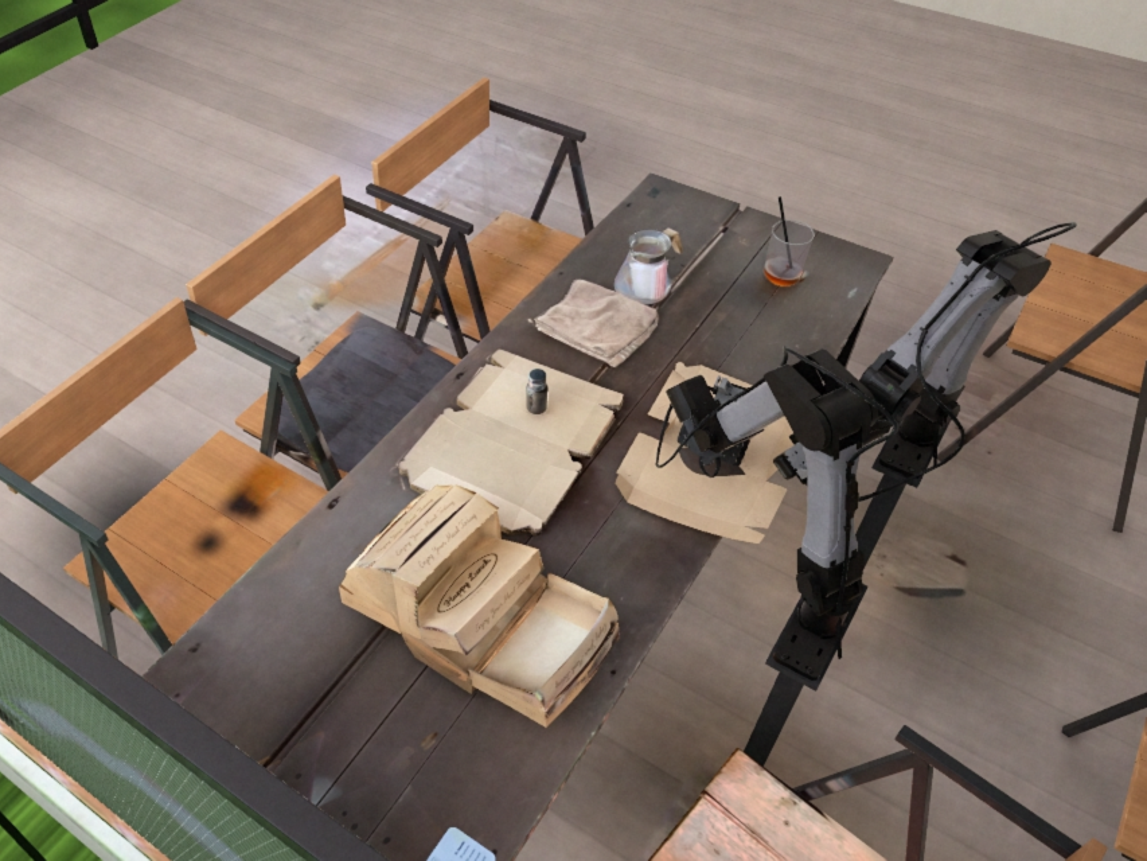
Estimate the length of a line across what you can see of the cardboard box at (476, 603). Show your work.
Real span ≈ 21.0 cm
Opposite edges: (435, 653), (525, 544)
Span in pixels = √((525 − 435)² + (653 − 544)²) = 141 px
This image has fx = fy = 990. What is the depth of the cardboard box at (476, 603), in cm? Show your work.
Depth = focal length × real span / span in pixels = 990 × 21.0 / 141 = 147.4 cm
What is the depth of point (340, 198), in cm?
220.1
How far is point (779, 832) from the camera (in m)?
1.557
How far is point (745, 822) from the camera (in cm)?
156.8
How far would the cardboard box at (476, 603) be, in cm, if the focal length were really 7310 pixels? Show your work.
Depth = focal length × real span / span in pixels = 7310 × 21.0 / 141 = 1088.7 cm
